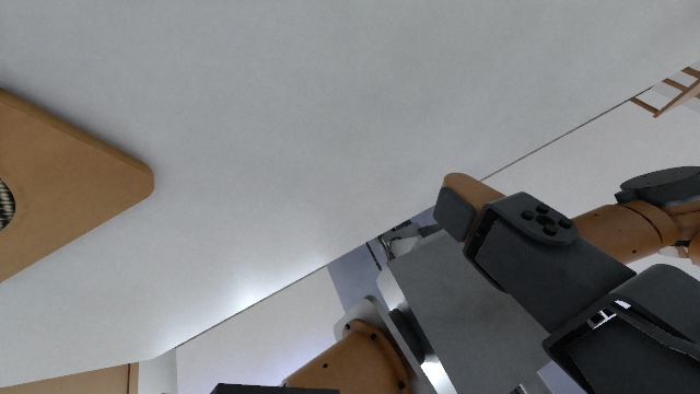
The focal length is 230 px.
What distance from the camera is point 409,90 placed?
167 mm

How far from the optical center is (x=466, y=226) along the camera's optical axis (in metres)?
0.104

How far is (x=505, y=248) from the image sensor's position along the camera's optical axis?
9.0 cm

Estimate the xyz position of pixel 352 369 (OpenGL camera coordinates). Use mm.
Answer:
(4, -267, -353)

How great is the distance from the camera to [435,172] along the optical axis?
0.296 meters

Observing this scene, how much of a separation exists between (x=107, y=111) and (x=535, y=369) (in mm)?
604

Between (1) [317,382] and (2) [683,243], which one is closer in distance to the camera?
(1) [317,382]

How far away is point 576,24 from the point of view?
7.43 inches

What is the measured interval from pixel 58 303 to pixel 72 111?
0.194 metres

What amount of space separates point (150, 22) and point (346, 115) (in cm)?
10.4

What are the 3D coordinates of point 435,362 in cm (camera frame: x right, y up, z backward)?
(15.2, -29.3, -40.2)

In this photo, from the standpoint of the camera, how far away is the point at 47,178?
10.5 centimetres

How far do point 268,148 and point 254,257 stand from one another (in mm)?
164

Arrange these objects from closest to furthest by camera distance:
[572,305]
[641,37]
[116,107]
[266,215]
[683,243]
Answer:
[572,305] → [116,107] → [266,215] → [641,37] → [683,243]

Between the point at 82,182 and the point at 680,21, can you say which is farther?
the point at 680,21

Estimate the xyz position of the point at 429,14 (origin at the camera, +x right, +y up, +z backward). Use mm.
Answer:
(45, 103, -129)

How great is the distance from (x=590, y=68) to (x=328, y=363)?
1.699 feet

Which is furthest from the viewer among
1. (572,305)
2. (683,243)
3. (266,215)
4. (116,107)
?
(683,243)

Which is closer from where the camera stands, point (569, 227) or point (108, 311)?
point (569, 227)

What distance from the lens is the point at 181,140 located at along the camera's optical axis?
0.410 ft

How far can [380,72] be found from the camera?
145 mm

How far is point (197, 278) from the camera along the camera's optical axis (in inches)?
9.78

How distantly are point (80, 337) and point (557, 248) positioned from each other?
0.413 meters
